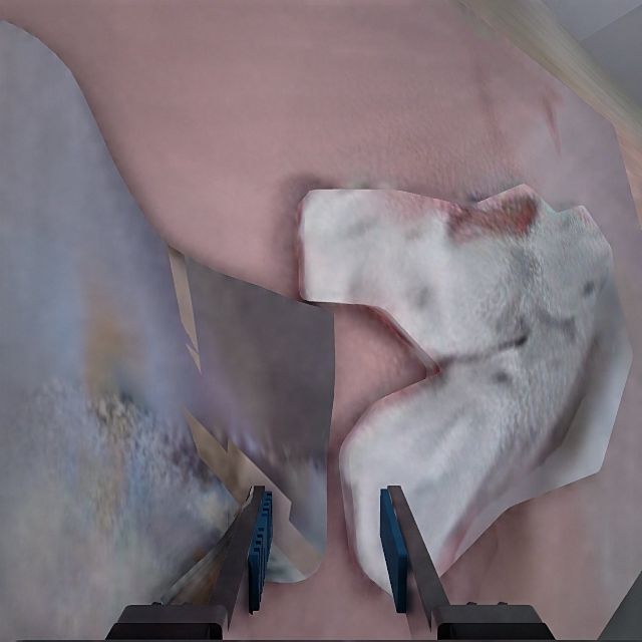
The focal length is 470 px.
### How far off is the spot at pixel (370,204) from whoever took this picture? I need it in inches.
Approx. 11.8 in.

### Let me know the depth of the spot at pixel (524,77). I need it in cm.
Approx. 59.4 cm.

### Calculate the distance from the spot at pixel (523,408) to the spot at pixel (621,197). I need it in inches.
Approx. 25.0 in.

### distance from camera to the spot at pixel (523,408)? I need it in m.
Approx. 0.370 m.

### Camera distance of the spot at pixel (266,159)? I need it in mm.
Approx. 266 mm.

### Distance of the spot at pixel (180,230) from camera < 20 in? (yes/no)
Yes.

